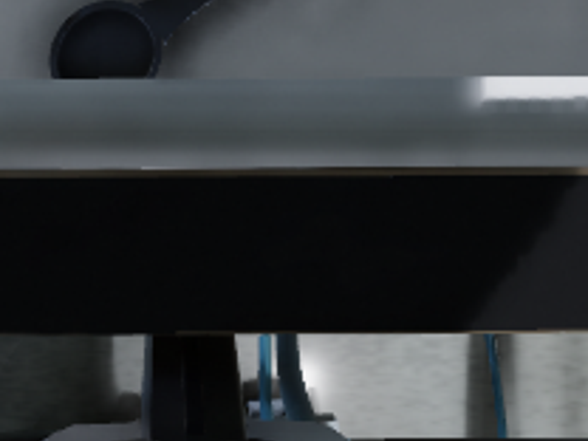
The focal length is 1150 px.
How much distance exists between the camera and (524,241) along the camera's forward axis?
13.4cm

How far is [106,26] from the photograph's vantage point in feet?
0.786

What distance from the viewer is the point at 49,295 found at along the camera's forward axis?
0.128 m

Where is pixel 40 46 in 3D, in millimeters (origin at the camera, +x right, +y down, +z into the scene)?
(-54, -37, 241)

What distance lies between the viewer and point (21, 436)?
0.852 metres

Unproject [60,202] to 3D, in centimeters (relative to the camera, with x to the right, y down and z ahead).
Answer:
(-2.6, -0.2, 12.7)

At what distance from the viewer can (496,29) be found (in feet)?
0.830

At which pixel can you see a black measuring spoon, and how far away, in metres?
[111,35], 0.240 metres

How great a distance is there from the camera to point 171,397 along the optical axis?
0.443 ft

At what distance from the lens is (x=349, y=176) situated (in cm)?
13.1

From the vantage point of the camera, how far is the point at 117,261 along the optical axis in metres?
0.128

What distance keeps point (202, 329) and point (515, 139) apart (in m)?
0.056
